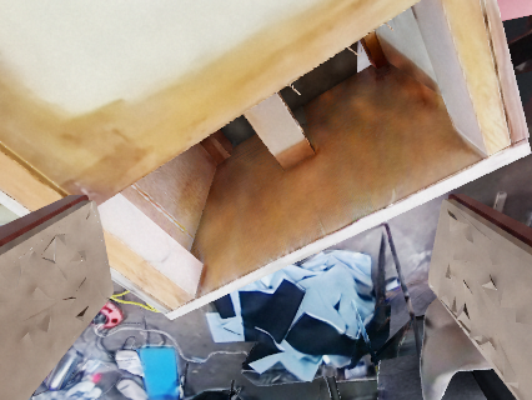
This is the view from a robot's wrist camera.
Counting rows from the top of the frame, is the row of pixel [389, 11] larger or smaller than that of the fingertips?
smaller

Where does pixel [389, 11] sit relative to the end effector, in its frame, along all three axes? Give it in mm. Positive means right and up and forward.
+77, +83, +173

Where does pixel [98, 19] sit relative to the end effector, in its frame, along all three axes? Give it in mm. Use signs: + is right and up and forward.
-112, +76, +174

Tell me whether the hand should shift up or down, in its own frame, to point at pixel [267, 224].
down

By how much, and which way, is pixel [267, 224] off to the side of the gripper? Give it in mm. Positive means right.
-15

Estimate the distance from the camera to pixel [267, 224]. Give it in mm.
384

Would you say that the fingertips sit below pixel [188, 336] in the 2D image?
no

